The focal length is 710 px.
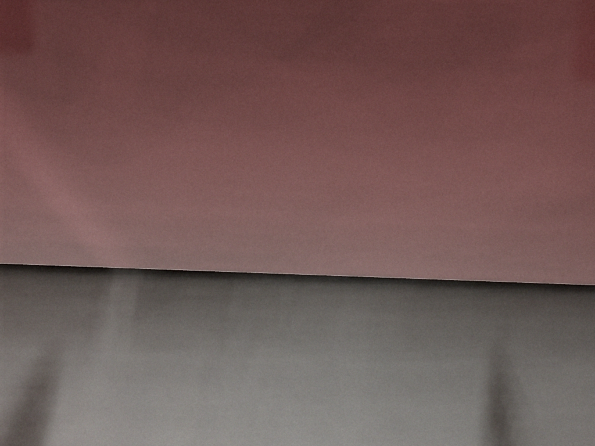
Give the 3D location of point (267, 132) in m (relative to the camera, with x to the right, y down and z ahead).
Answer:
(-0.003, -0.010, 0.080)

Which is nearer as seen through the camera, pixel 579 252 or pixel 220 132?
pixel 220 132

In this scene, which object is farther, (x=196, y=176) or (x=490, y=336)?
(x=490, y=336)

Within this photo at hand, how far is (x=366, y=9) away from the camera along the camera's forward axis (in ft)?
0.20

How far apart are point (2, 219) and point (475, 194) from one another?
0.07 metres

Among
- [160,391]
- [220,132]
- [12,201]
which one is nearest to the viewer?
[220,132]

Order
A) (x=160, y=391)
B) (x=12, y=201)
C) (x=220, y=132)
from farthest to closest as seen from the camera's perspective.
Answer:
(x=160, y=391) > (x=12, y=201) > (x=220, y=132)

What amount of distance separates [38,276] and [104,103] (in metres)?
0.07

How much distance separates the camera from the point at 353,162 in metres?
0.09

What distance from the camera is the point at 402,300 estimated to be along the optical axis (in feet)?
0.44

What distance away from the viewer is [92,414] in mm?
122

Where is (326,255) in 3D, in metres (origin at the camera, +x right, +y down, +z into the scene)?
(0.005, 0.006, 0.120)

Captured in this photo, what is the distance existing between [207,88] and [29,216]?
0.158 ft

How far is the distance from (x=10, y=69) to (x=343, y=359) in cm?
7.9

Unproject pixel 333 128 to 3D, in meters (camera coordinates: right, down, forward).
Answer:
(0.004, -0.011, 0.079)

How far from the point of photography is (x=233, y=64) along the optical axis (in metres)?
0.07

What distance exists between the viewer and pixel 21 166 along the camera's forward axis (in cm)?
9.1

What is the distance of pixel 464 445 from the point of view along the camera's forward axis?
0.401 ft

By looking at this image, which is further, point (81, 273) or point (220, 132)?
point (81, 273)

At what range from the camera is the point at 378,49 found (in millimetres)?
65

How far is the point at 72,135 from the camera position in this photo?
8.3cm

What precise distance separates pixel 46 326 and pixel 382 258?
61mm

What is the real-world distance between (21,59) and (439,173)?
0.05 meters
